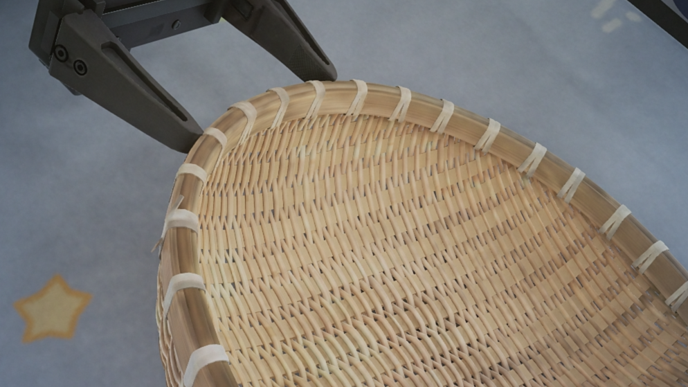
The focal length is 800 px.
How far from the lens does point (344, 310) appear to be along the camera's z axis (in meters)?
0.38

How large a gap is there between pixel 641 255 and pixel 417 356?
0.421 feet

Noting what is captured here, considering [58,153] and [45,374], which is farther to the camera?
[58,153]

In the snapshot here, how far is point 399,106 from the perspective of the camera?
1.342 ft

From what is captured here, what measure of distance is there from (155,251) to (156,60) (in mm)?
129

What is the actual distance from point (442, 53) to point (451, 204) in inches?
5.02

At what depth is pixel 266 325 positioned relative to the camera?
351mm

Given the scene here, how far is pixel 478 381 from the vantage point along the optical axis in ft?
1.25

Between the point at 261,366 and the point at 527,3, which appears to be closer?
the point at 261,366

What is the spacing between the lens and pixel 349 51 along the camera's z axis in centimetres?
51.1

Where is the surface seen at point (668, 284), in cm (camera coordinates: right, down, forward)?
(16.0, 4.5, 39.3)

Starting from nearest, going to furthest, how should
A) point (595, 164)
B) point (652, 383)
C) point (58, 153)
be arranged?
point (652, 383), point (58, 153), point (595, 164)

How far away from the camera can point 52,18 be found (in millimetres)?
318

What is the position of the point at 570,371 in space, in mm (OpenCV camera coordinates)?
(112, 88, 395)

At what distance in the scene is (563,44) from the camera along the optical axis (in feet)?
1.74

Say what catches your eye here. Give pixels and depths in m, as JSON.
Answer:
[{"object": "woven basket", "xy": [180, 331], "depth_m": 0.244}]

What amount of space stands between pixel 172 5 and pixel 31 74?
0.15 metres

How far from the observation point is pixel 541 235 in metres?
0.43
